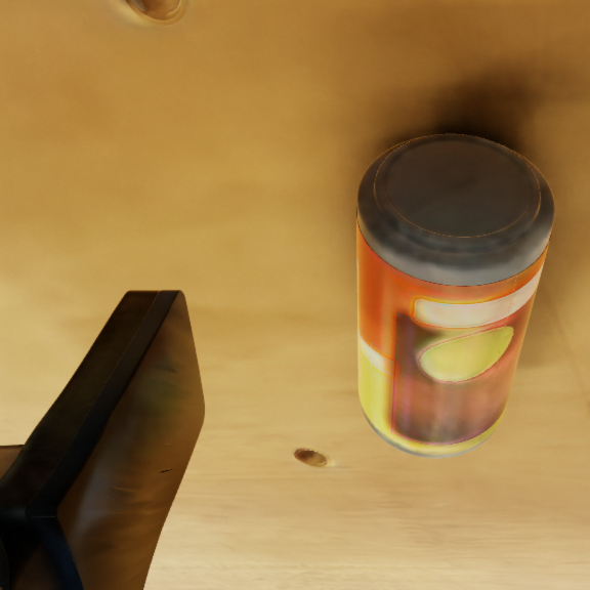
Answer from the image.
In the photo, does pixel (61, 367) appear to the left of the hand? Yes
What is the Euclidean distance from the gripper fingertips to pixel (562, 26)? Around 2in, I'd say.
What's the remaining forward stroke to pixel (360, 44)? Approx. 1in.
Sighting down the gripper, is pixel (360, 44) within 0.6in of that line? No
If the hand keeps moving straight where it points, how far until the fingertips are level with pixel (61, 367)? I'd say 3in.
